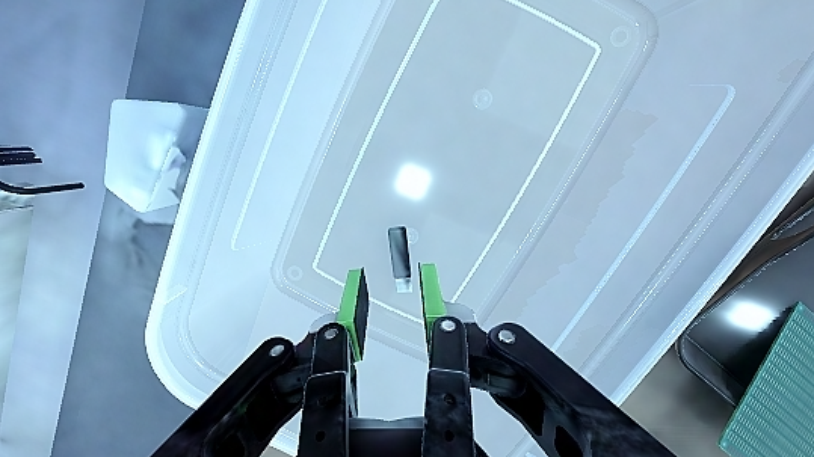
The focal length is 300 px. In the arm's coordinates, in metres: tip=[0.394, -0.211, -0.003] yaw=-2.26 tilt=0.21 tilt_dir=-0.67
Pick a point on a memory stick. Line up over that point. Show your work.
Memory stick: at (400, 266)
Going straight down, the gripper lands at: (396, 240)
Error right in the picture ≈ 0.001 m
Error up in the picture ≈ -0.021 m
Picture right, in the arm's axes = (cos(yaw), sin(yaw)) = (cos(-2.26), sin(-2.26)) = (-0.636, -0.772)
Picture up, in the arm's axes = (-sin(yaw), cos(yaw)) = (0.772, -0.636)
Move = error right × picture right + error up × picture up = 0.001 × (-0.636, -0.772) + (-0.021) × (0.772, -0.636) = (-0.017, 0.013) m
Target = tip + move = (0.394, -0.211) + (-0.017, 0.013) = (0.377, -0.198) m
Length of the move = √((-0.017)² + 0.013²) = 0.021 m
Lined up before the move (within 0.02 m)? 0.021 ≥ 0.02, so no
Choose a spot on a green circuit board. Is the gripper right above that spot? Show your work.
Green circuit board: at (804, 379)
Going straight down, the gripper lands at: (396, 240)
Error right in the picture ≈ 0.277 m
Error up in the picture ≈ -0.130 m
Picture right, in the arm's axes = (cos(yaw), sin(yaw)) = (cos(-2.26), sin(-2.26)) = (-0.636, -0.772)
Picture up, in the arm's axes = (-sin(yaw), cos(yaw)) = (0.772, -0.636)
Move = error right × picture right + error up × picture up = 0.277 × (-0.636, -0.772) + (-0.130) × (0.772, -0.636) = (-0.277, -0.131) m
Target = tip + move = (0.394, -0.211) + (-0.277, -0.131) = (0.117, -0.342) m
Length of the move = √((-0.277)² + (-0.131)²) = 0.306 m
Lined up (within 0.02 m)? 0.306 ≥ 0.02, so no
